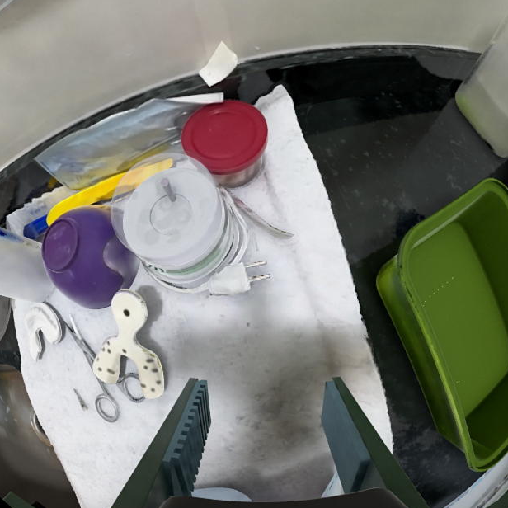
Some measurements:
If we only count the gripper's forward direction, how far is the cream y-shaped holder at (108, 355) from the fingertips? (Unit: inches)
4 in.
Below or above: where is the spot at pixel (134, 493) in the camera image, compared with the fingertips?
Below.
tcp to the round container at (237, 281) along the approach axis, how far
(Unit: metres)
0.12 m.
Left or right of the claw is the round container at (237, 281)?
Left.
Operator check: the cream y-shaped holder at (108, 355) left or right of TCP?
Left.
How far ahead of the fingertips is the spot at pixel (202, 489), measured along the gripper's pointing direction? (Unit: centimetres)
7 cm.
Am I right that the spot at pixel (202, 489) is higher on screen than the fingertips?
No.
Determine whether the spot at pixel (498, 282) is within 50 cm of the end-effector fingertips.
Yes.
